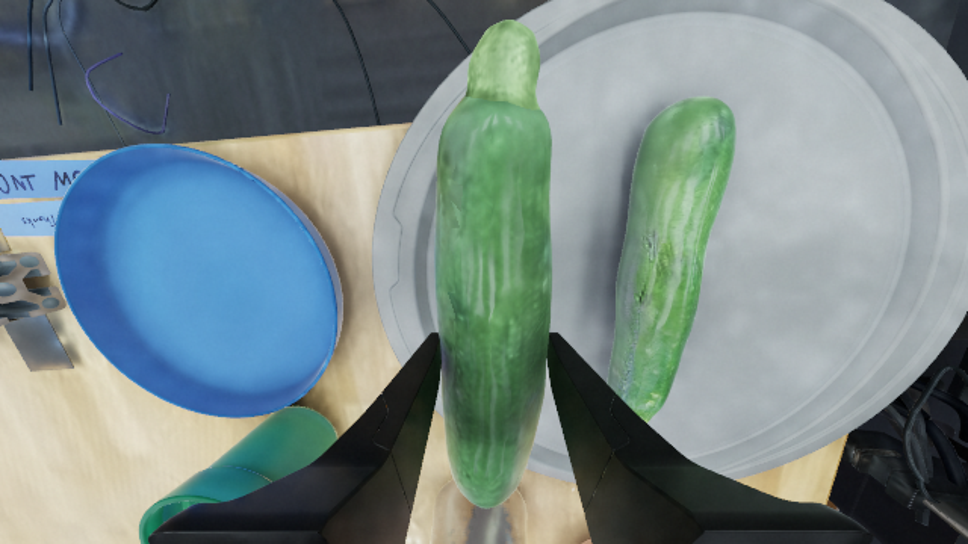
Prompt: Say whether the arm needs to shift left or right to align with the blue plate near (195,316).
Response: left

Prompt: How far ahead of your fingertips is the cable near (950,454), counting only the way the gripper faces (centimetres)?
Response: 2.6

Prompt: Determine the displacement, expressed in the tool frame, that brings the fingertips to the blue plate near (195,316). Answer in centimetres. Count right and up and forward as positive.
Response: (-21.3, -5.1, 7.5)

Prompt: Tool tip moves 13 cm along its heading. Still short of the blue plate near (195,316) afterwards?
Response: no

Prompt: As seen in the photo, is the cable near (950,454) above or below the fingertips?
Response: below

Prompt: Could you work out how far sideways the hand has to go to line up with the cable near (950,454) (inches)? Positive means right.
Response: 13.9

